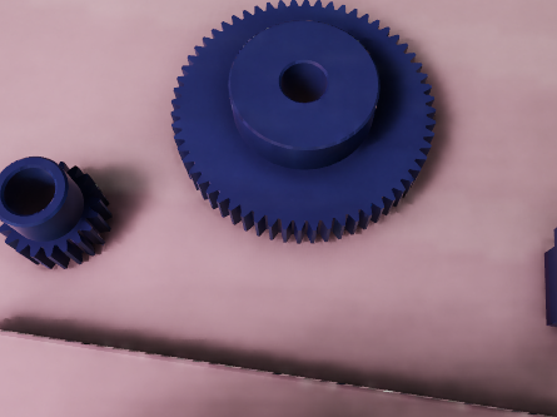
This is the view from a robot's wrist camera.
pixel (10, 184) depth (centimeters) = 12
distance camera to the large blue gear at (346, 109) (centimeters) = 13
Distance (pixel (496, 172), the large blue gear at (346, 109)) (centimeters) = 4
est. distance pixel (242, 29) to pixel (10, 184) (centimeters) = 7
